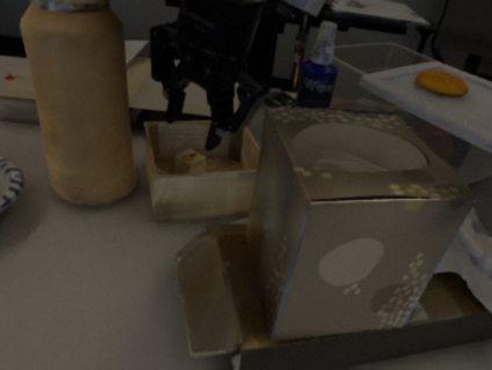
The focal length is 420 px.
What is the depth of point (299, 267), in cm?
25.8
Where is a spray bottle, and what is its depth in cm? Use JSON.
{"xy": [312, 79], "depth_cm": 56.0}
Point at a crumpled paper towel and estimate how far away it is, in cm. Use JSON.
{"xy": [487, 281], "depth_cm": 37.0}
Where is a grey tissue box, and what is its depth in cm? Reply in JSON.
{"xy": [312, 220], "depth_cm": 23.4}
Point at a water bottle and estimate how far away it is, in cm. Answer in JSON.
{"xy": [91, 49], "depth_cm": 38.5}
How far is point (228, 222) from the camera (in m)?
0.48
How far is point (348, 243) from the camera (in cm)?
25.3
